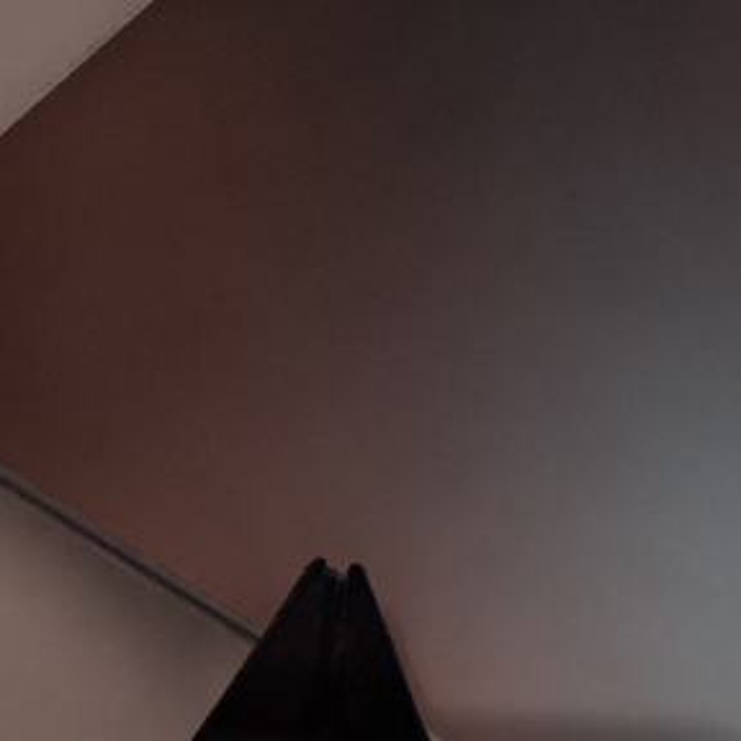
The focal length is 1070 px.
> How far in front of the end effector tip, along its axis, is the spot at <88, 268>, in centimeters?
5.8
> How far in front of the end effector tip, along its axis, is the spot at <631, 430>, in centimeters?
3.8
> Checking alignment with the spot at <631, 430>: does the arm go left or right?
right
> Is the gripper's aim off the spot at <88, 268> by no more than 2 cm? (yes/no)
no
